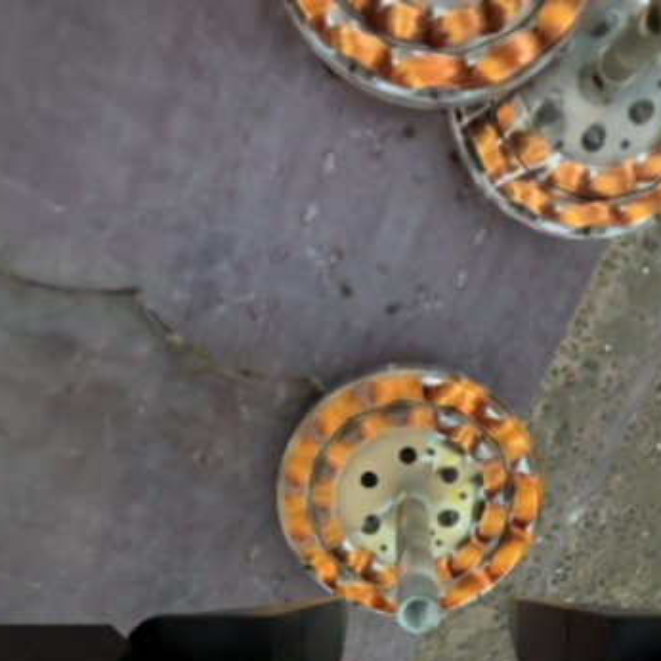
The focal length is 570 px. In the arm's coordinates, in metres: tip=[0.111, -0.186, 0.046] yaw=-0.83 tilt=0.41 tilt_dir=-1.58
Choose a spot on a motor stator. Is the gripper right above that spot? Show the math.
Motor stator: pixel (413, 402)
Spot straight below the gripper: (406, 566)
Error right in the picture ~ 0.024 m
Error up in the picture ~ 0.038 m
Picture right, in the arm's axes = (cos(yaw), sin(yaw)) = (cos(-0.83), sin(-0.83)) = (0.675, -0.738)
Picture up, in the arm's axes = (-sin(yaw), cos(yaw)) = (0.738, 0.675)
Move = error right * picture right + error up * picture up = 0.024 * (0.675, -0.738) + 0.038 * (0.738, 0.675) = (0.044, 0.008) m
New position = tip + move = (0.111, -0.186) + (0.044, 0.008) = (0.155, -0.178) m
Length of the move = sqrt(0.044**2 + 0.008**2) = 0.045 m
Lined up (within 0.02 m)? 0.045 >= 0.02, so no
